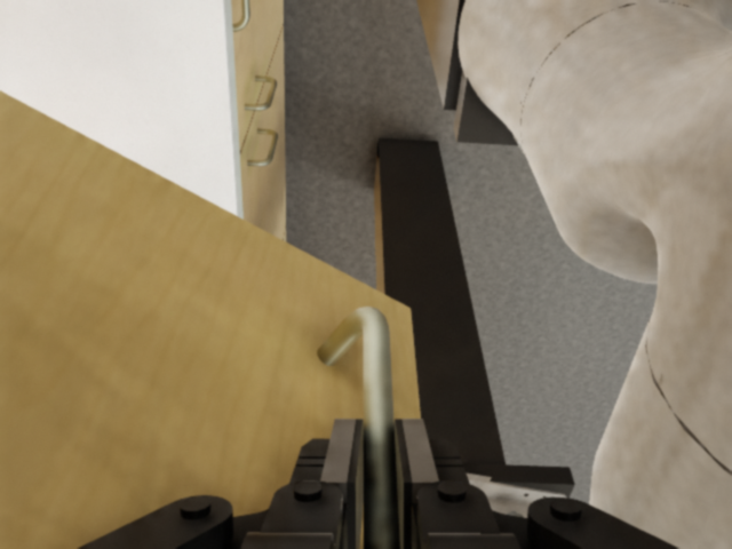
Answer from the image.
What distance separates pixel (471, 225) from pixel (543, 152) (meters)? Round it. It comes to 1.37 m.
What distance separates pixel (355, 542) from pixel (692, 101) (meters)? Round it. It comes to 0.15 m.
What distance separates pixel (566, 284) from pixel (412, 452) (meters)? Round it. It comes to 1.72 m.
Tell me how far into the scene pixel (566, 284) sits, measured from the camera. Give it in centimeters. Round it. Estimated at 177 cm.
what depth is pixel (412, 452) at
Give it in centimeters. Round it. Roughly 13 cm from the viewpoint.
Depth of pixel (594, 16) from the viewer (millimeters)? Around 307 mm.
